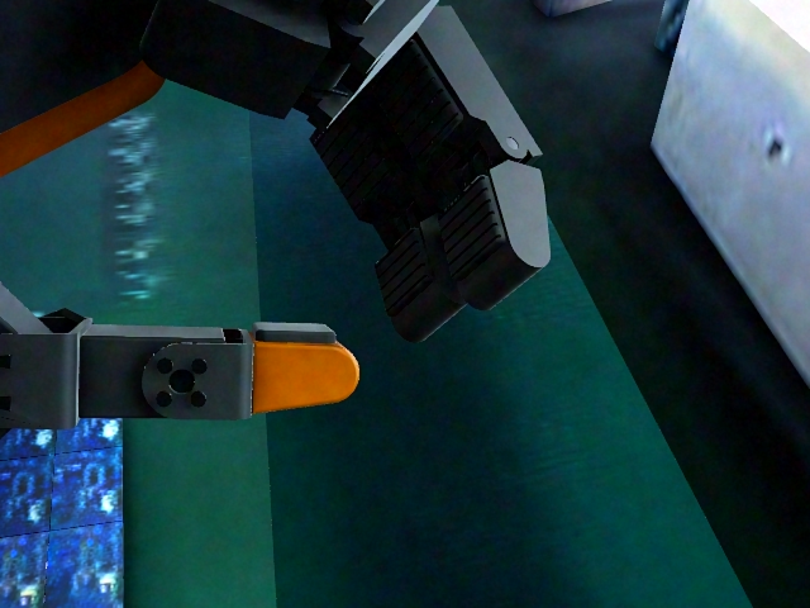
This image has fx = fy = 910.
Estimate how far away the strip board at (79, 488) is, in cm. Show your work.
Physical size ≈ 2.8 cm
Edge pixels: (53, 488), (122, 488)
Apparent size = 122 - 53 = 69 px
Distance from the camera = focal length × physical size / apparent size = 910 × 2.8 / 69 = 36.9 cm
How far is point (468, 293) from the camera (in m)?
0.232
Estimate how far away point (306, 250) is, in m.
0.540
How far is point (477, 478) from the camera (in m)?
0.408
